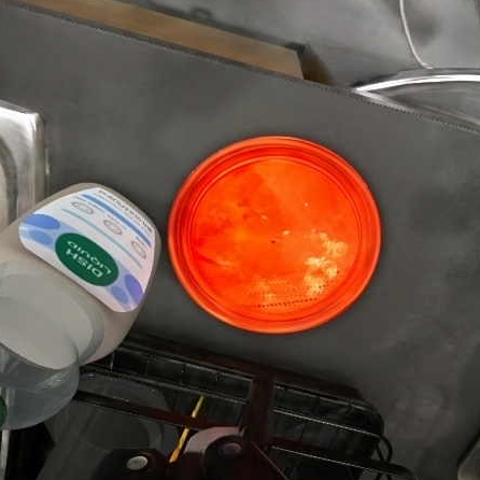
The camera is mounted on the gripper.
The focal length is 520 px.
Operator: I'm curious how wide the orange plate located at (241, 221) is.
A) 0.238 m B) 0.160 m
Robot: B
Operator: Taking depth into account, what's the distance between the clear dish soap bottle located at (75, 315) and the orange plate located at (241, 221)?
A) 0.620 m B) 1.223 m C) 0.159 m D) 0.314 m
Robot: C
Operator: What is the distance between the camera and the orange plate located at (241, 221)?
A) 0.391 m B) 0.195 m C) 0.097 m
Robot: A
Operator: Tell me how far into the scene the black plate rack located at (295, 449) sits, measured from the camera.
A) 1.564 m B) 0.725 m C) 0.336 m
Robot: C
